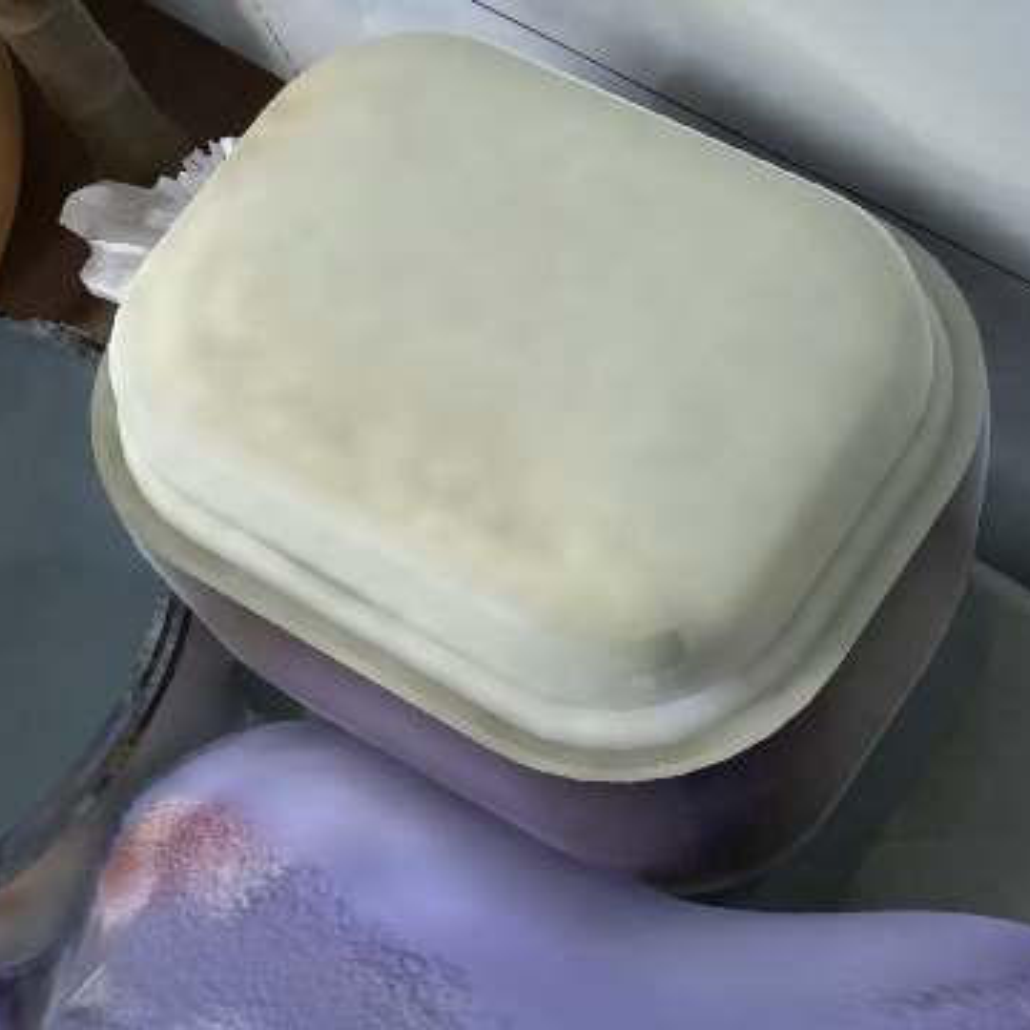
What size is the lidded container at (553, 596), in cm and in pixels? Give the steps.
Physical span ≈ 29.9 cm
Edges: (174, 225), (932, 654)
Apparent span = √((932 - 174)² + (654 - 225)²) = 871 px
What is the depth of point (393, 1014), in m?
0.910
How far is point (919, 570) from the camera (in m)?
0.870
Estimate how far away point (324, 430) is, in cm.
86.1
